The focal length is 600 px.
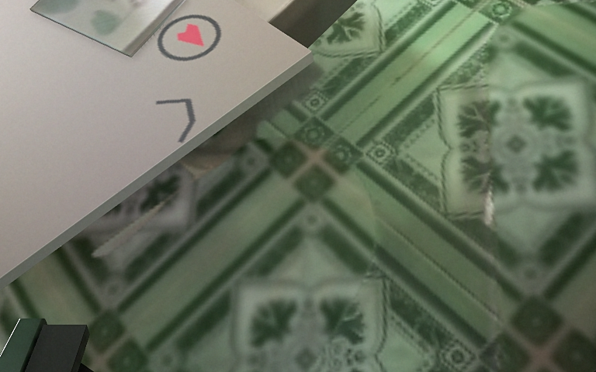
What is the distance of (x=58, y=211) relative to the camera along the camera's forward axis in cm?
41.7

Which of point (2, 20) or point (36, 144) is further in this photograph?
point (2, 20)

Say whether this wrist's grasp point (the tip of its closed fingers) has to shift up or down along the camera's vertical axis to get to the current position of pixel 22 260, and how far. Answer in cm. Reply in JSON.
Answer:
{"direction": "down", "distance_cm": 3.0}

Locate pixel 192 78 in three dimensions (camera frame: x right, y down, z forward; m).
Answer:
(-0.078, -0.079, 0.446)

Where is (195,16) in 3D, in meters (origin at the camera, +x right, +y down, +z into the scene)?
(-0.080, -0.133, 0.473)

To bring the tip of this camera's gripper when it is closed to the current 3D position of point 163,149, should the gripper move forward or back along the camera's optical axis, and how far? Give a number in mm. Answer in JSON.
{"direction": "forward", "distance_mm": 296}

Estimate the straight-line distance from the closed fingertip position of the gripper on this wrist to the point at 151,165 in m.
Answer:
0.31

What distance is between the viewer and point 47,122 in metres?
0.46

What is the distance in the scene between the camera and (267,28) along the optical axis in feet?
1.49

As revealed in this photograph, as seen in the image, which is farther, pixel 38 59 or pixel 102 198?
pixel 38 59

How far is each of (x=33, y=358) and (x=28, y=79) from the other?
43.0cm

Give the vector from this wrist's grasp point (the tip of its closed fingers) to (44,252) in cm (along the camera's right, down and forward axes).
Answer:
(-18.2, 2.5, 28.5)

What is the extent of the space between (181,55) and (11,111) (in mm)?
141

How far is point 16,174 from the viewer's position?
438 millimetres

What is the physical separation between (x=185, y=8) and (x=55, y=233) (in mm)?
202

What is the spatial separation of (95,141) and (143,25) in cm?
10.4

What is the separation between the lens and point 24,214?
0.42 m

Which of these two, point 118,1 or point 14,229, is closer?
point 14,229

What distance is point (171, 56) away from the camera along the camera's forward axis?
459 millimetres

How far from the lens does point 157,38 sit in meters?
0.47

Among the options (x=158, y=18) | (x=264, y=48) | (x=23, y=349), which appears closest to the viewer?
(x=23, y=349)

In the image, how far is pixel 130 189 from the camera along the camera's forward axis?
42.1 centimetres

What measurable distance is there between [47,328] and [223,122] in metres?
0.33

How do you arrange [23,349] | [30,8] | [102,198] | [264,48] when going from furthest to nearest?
[30,8] > [264,48] > [102,198] > [23,349]

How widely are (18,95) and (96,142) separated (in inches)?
3.59

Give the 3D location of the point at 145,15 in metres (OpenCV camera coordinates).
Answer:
(-0.121, -0.136, 0.480)

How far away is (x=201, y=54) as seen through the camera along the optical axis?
454mm
